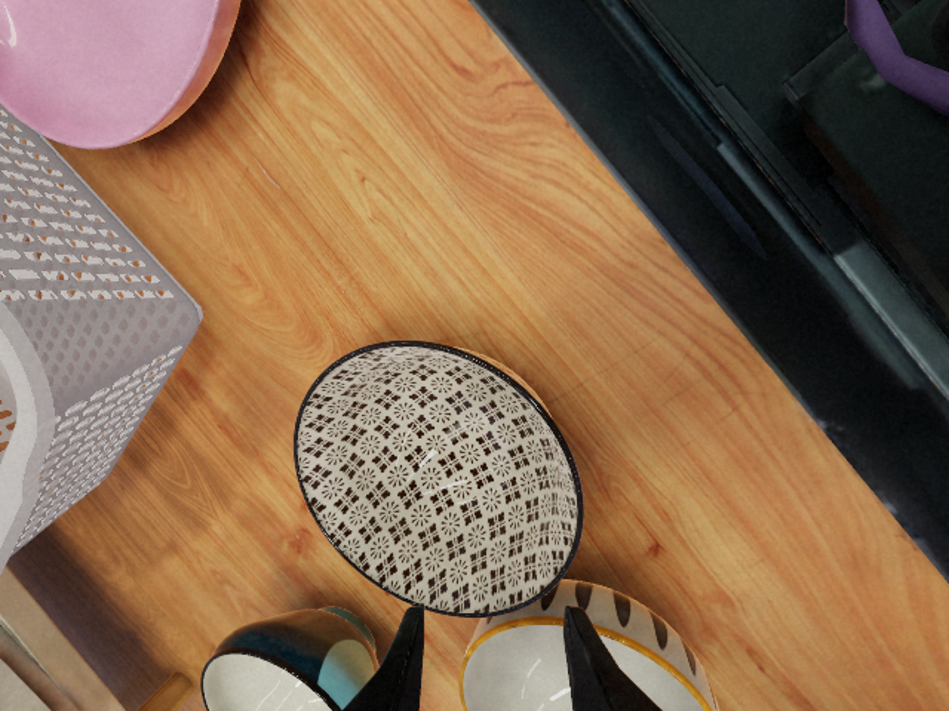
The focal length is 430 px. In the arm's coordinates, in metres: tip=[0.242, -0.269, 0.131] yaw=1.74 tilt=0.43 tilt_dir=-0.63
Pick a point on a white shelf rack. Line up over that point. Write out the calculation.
White shelf rack: pixel (48, 636)
Spot straight below the gripper: (532, 526)
Error right in the picture ≈ -0.368 m
Error up in the picture ≈ -0.187 m
Picture right, in the arm's axes = (cos(yaw), sin(yaw)) = (cos(1.74), sin(1.74)) = (-0.168, 0.986)
Picture up, in the arm's axes = (-sin(yaw), cos(yaw)) = (-0.986, -0.168)
Move = error right * picture right + error up * picture up = -0.368 * (-0.168, 0.986) + (-0.187) * (-0.986, -0.168) = (0.246, -0.331) m
Target = tip + move = (0.242, -0.269) + (0.246, -0.331) = (0.488, -0.600) m
Length of the move = sqrt(0.246^2 + (-0.331)^2) = 0.412 m
Lined up to begin with (within 0.02 m)? 0.412 >= 0.02, so no
